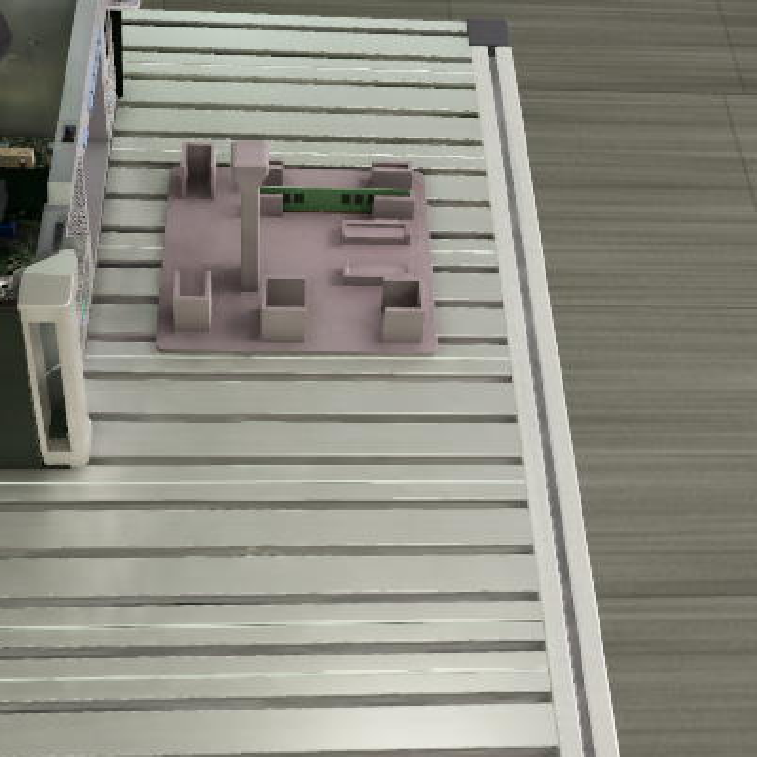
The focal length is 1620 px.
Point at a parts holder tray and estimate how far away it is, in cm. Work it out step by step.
Position in the image: (334, 295)
Edges: (163, 247), (430, 247)
Apparent size = 430 − 163 = 267 px
Real size ≈ 21.9 cm
Distance = focal length × real size ÷ apparent size = 1620 × 21.9 ÷ 267 = 132.9 cm
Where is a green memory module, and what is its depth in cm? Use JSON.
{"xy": [348, 205], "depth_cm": 136.3}
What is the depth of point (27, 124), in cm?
138.1
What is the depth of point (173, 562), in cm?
112.2
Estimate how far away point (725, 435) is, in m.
2.267
